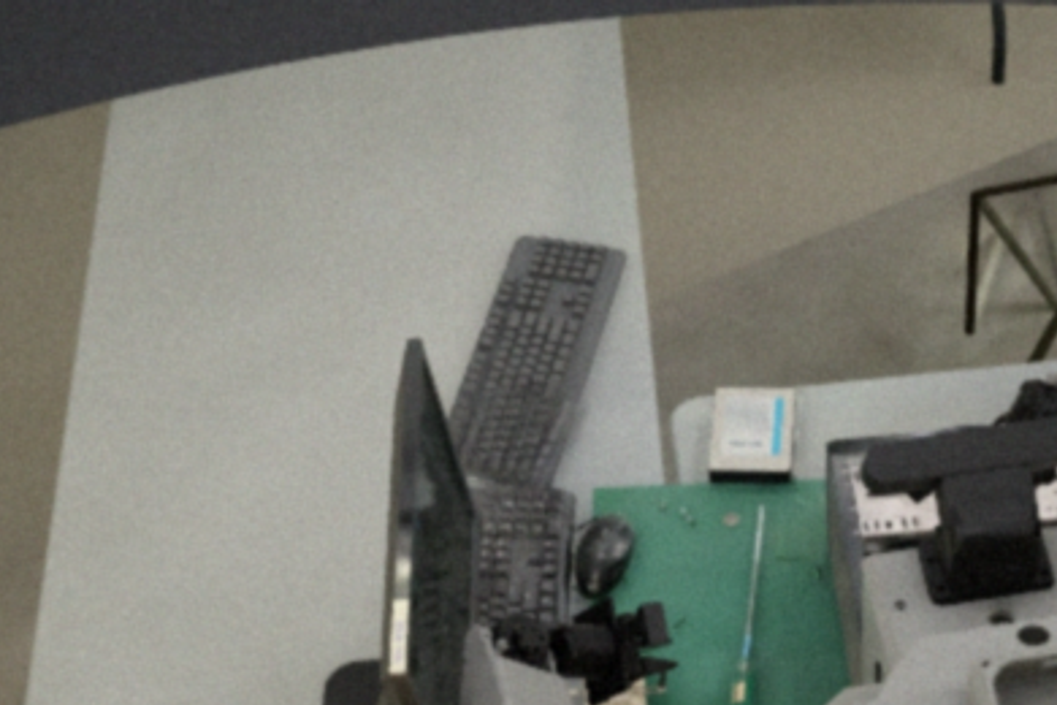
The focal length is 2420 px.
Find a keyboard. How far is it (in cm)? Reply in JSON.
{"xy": [510, 421], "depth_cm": 301.5}
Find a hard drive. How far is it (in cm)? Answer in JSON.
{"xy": [741, 440], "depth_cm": 296.7}
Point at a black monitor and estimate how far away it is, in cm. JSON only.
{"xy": [448, 551], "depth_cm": 261.3}
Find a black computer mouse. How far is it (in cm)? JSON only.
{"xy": [603, 559], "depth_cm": 283.8}
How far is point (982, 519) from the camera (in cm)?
183.3
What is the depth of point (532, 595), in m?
2.806
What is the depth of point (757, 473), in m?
2.935
